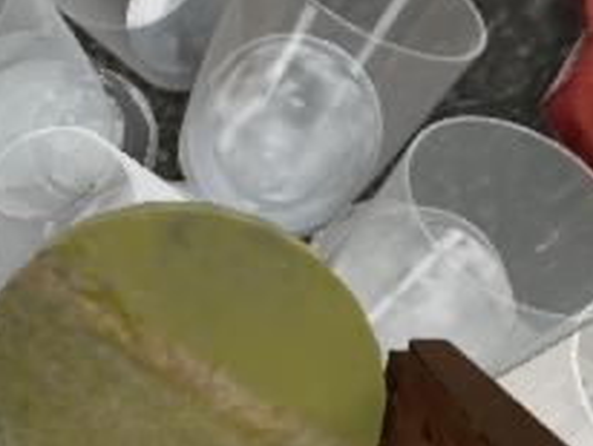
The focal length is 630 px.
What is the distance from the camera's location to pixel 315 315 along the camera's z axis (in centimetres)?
6.0

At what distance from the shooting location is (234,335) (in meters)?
0.06

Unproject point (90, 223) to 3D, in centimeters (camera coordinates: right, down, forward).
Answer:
(-1.9, 0.0, 5.4)

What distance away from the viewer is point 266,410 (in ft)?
0.20

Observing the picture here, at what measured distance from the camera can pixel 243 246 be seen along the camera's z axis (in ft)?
0.19

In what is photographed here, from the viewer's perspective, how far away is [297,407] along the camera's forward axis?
6.2cm

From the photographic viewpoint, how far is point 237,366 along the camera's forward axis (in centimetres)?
6.0

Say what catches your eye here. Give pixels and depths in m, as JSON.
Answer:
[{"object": "lime slice", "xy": [191, 349], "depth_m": 0.058}]

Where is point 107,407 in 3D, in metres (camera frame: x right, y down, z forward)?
(-0.019, 0.018, 0.058)

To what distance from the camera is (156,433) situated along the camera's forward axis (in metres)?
0.06

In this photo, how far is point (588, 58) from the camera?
337 millimetres
